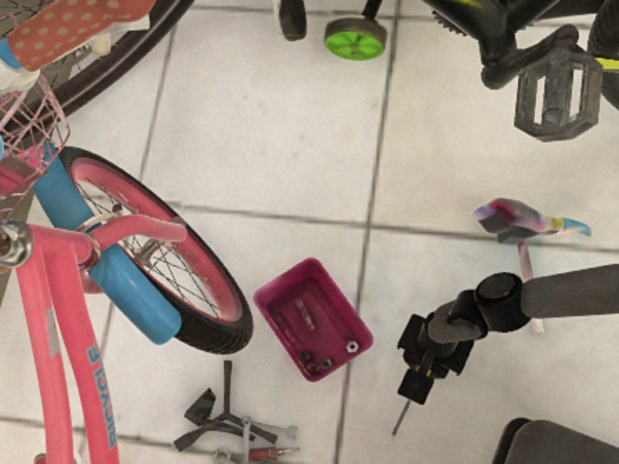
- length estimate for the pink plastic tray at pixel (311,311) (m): 0.2
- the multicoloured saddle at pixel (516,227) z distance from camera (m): 1.3
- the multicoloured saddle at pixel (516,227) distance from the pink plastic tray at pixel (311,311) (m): 0.4
